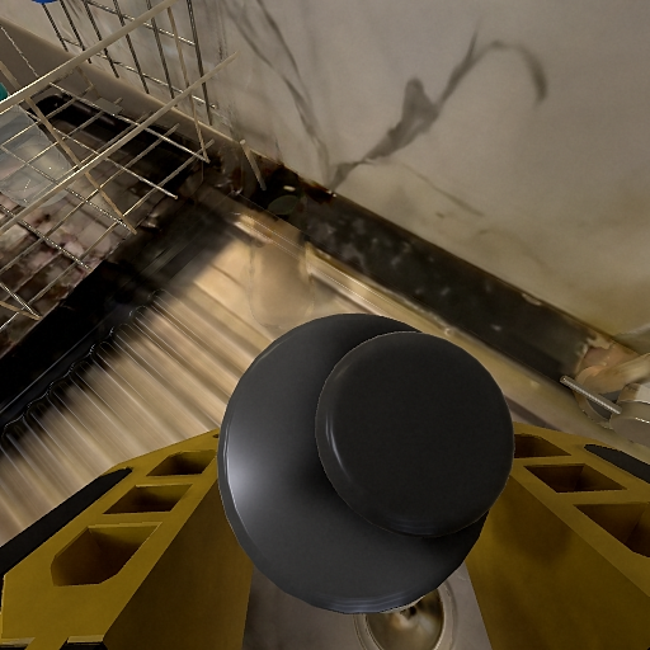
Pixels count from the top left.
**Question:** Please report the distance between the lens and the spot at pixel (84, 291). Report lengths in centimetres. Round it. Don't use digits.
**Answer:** twenty-nine centimetres

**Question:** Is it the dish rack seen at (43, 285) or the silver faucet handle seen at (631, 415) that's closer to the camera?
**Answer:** the silver faucet handle

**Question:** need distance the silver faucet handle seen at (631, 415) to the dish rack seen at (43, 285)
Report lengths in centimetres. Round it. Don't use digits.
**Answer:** forty-nine centimetres

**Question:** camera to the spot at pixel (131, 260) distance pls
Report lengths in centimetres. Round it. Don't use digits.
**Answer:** thirty-two centimetres

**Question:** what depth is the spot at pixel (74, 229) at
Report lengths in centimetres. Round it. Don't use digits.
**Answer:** thirty-three centimetres

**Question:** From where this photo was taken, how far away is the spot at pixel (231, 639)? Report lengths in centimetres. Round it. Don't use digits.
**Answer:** six centimetres

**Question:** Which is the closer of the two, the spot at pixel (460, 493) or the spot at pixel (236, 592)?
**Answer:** the spot at pixel (460, 493)

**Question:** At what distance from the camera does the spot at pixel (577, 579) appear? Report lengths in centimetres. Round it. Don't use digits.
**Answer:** four centimetres

